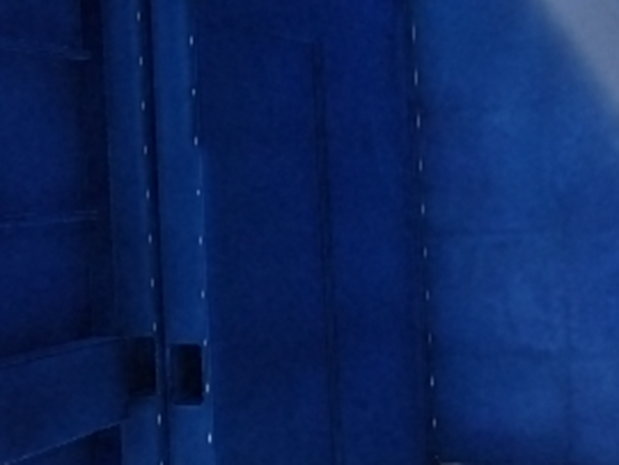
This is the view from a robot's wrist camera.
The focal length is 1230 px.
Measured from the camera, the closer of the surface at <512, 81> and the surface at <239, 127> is the surface at <239, 127>.
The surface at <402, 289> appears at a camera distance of 336 millimeters.
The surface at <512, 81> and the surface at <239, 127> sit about 102 millimeters from each other.
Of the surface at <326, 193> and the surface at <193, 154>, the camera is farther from the surface at <326, 193>.
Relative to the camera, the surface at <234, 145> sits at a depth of 260 millimeters.
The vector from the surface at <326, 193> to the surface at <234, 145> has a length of 43 millimeters.
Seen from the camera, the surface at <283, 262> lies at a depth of 278 millimeters.
